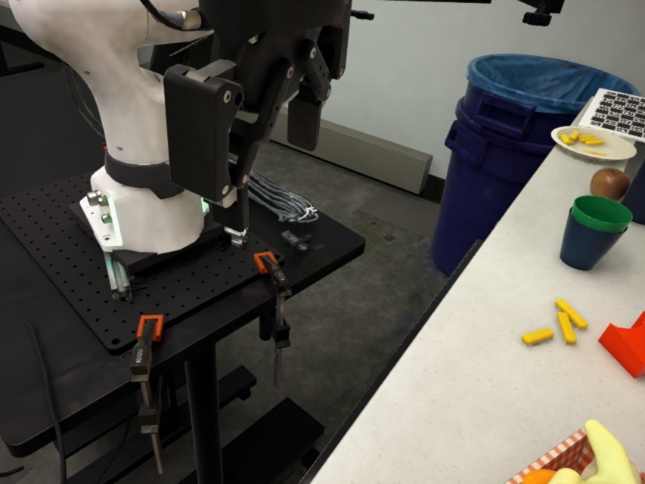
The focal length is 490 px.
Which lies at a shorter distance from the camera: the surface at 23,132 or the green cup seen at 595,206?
The green cup seen at 595,206.
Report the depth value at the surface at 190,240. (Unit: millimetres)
About 739mm.
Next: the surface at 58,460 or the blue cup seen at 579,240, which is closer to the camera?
The blue cup seen at 579,240.
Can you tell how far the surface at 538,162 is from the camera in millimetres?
About 1696mm.
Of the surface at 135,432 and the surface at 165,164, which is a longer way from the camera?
The surface at 135,432.
